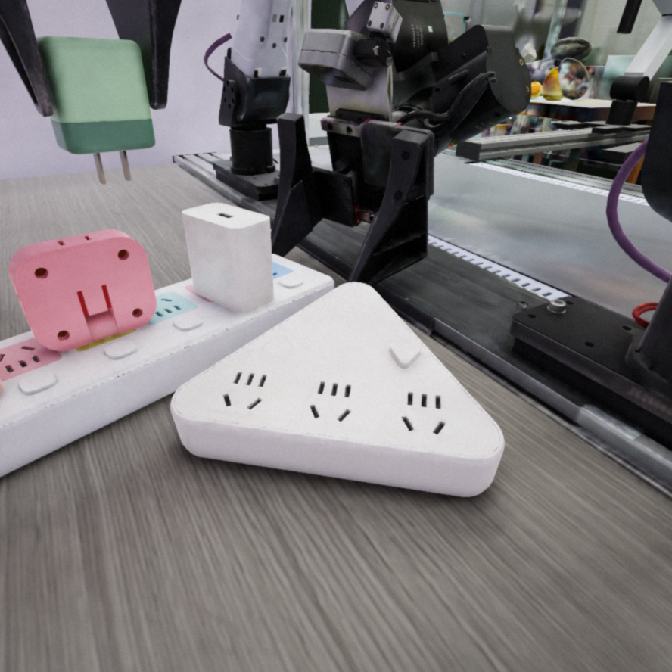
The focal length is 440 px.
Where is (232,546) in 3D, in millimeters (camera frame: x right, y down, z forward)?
(-42, 85, 178)

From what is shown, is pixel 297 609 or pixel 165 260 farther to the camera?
pixel 165 260

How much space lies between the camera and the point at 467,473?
7.38 inches

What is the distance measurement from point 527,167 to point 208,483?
87.4cm

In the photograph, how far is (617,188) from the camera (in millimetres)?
304

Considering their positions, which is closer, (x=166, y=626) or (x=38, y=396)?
(x=166, y=626)

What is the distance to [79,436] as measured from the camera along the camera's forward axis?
22.3cm

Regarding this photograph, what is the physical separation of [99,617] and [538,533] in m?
0.172

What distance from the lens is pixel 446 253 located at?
18.00 inches

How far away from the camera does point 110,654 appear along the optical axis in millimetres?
144

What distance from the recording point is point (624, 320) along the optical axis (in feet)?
0.972

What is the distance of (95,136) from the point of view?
0.200 metres

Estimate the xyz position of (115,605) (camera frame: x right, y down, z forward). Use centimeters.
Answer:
(-7.9, 9.7, 15.8)

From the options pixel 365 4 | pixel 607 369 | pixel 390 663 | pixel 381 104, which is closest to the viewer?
pixel 390 663

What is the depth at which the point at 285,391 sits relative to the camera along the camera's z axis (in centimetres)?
20.9

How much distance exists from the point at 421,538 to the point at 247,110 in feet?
1.904

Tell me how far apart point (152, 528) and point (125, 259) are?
0.459ft

